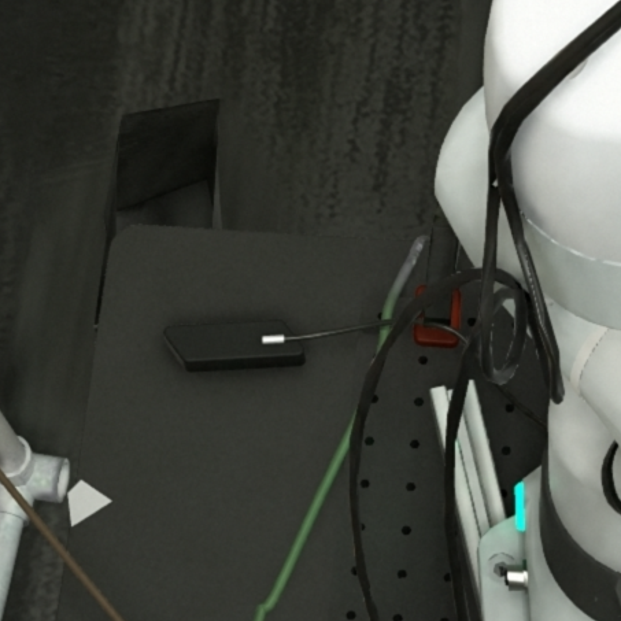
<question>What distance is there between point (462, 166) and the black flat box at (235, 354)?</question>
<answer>That's roughly 0.43 m.</answer>
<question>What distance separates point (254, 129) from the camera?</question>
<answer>Looks like 2.71 m.</answer>
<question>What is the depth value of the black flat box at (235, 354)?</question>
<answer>Its depth is about 1.61 m.</answer>
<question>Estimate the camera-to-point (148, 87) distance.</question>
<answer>2.74 m or so.</answer>
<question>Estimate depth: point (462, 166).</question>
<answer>Roughly 1.20 m.</answer>
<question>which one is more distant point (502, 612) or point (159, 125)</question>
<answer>Point (159, 125), it's more distant.</answer>
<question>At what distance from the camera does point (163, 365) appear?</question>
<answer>It's about 1.63 m away.</answer>
